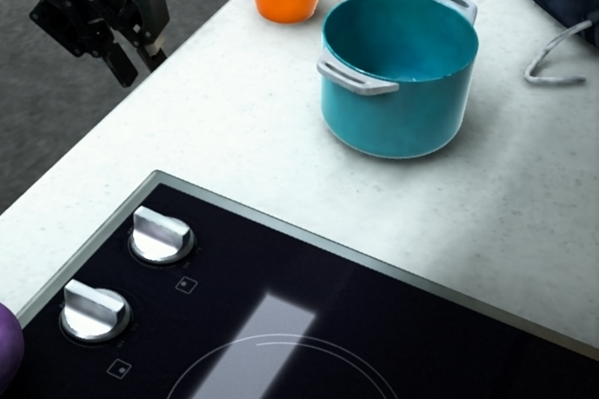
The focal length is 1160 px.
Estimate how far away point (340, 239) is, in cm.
78.6
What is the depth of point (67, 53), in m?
2.427
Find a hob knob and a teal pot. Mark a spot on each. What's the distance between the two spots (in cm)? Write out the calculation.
Hob knob: at (166, 238), depth ≈ 75.7 cm
Teal pot: at (392, 103), depth ≈ 81.2 cm
Gap across the image ≈ 17.6 cm
Depth gap = 81.2 - 75.7 = 5.5 cm
Straight-line distance = √(gap across the image² + depth gap²) = √(17.6² + 5.5²) = 18.4 cm
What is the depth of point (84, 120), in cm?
225.3
